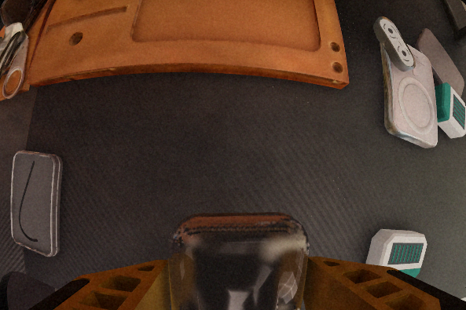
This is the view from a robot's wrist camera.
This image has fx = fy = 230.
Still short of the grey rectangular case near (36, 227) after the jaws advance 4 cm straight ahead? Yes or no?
yes
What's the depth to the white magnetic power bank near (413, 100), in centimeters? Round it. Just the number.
14
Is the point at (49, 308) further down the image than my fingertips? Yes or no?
yes
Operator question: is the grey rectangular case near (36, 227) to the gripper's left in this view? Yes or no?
yes
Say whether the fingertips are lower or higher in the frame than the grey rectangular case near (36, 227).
lower
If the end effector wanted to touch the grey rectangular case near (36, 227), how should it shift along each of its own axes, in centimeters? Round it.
left by 16, down by 3, forward by 6
